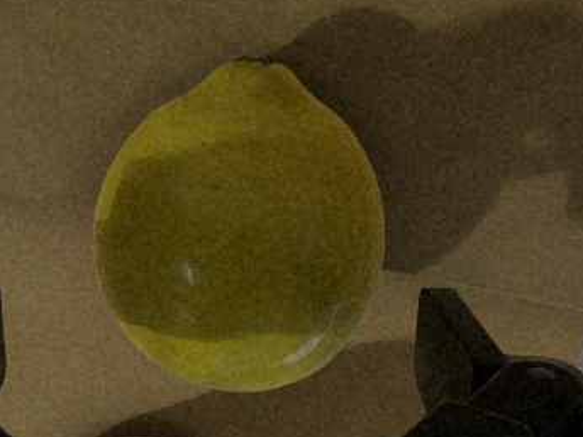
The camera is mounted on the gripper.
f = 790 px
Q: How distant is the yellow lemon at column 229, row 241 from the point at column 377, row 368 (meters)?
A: Looks like 0.140 m.
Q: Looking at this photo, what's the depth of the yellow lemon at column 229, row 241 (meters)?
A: I'd estimate 0.151 m.
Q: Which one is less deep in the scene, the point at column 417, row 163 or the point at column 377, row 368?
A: Pretty sure it's the point at column 417, row 163.
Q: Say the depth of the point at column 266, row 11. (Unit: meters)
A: It's 0.200 m away.
